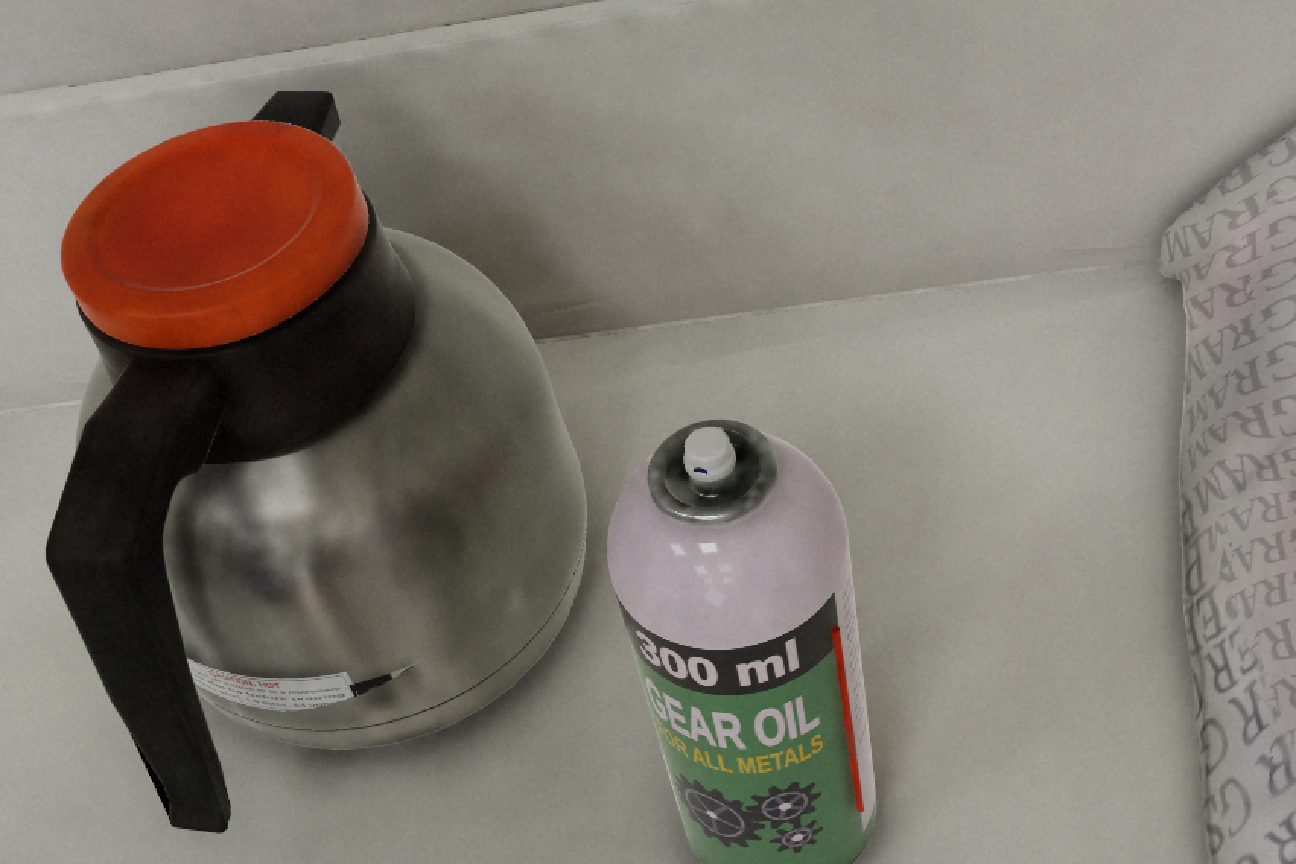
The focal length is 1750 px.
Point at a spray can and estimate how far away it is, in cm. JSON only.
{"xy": [781, 715], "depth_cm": 47.2}
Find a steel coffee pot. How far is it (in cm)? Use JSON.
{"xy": [343, 438], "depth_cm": 53.3}
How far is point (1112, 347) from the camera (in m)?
0.661
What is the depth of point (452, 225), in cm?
67.1
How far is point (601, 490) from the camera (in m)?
0.669
